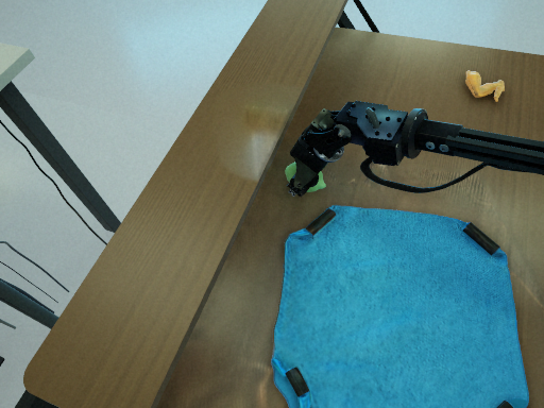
**Question:** Along the viewing direction, how far away is the chicken wing at [474, 86]?
A. 69 cm
B. 32 cm
C. 15 cm
**Answer:** A. 69 cm

**Question:** Of the surface at [353, 150] and the surface at [346, 135], which has the smaller depth?
A. the surface at [353, 150]
B. the surface at [346, 135]
**Answer:** B. the surface at [346, 135]

**Question:** Does the surface at [379, 248] or the surface at [118, 383] sit farther from the camera?
A. the surface at [379, 248]
B. the surface at [118, 383]
**Answer:** A. the surface at [379, 248]

**Question:** How far does the surface at [219, 255] lie from the point of view of this shot?
A. 76 cm
B. 43 cm
**Answer:** B. 43 cm

**Question:** whether the surface at [265, 271] is farther from the viewer than the surface at [358, 167]
A. Yes
B. No
**Answer:** B. No

**Question:** Calculate the distance from the chicken wing at [474, 86] to the surface at [346, 135].
A. 39 cm
B. 11 cm
C. 26 cm
D. 17 cm
**Answer:** A. 39 cm

**Question:** Measure the surface at [265, 271] to the surface at [219, 255], straight line.
A. 14 cm
B. 8 cm
C. 23 cm
D. 5 cm
**Answer:** A. 14 cm

